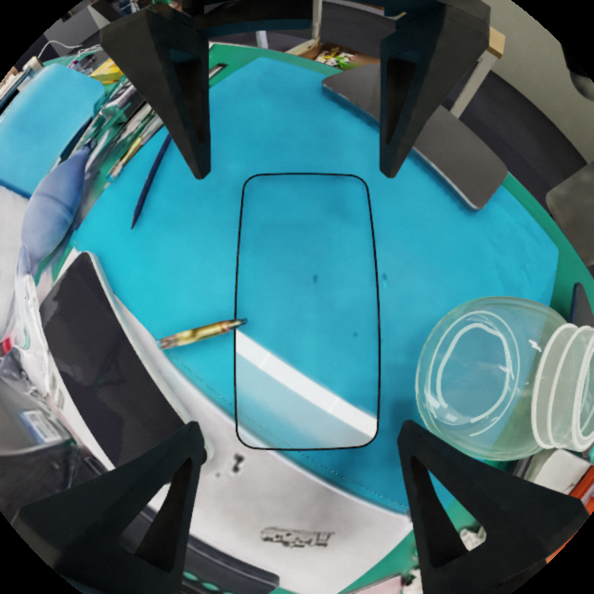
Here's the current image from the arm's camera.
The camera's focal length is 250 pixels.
Estimate the true distance between the white flat slab seen at (223, 501) and the spot at (359, 510).
A: 1.5 inches
B: 3.0 inches
C: 6.2 inches
B

what is distance of the blue rubber air blower seen at (44, 233) to the camera
A: 2.1 inches
B: 4.2 inches
B

what depth is the crumpled clear wrapper seen at (17, 340) at
A: 4.6 inches
B: 3.1 inches
A

Between the dark grey phone seen at (463, 164) and the white flat slab seen at (223, 501), which is nearer the lens?
A: the white flat slab
B: the dark grey phone
A

If I'm looking through this camera, how far away is the screen protector seen at (320, 351)?
A: 9.3 inches
B: 4.6 inches
B

